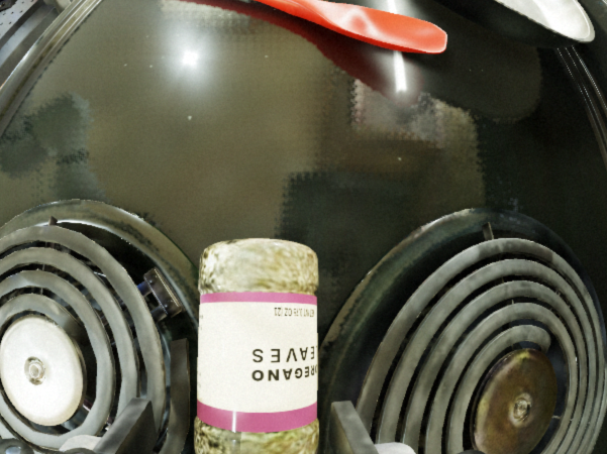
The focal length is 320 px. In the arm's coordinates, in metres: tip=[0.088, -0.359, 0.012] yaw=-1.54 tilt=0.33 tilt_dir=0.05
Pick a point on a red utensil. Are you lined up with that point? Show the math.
Red utensil: pixel (415, 34)
Where the gripper would land: (243, 407)
Error right in the picture ~ 0.123 m
Error up in the picture ~ 0.224 m
Picture right, in the arm's axes = (cos(yaw), sin(yaw)) = (cos(-1.54), sin(-1.54)) = (0.031, -1.000)
Picture up, in the arm's axes = (-sin(yaw), cos(yaw)) = (1.000, 0.031)
Move = error right * picture right + error up * picture up = 0.123 * (0.031, -1.000) + 0.224 * (1.000, 0.031) = (0.228, -0.116) m
Target = tip + move = (0.088, -0.359) + (0.228, -0.116) = (0.316, -0.475) m
Length of the move = sqrt(0.228**2 + (-0.116)**2) = 0.256 m
Lined up (within 0.02 m)? 0.256 >= 0.02, so no
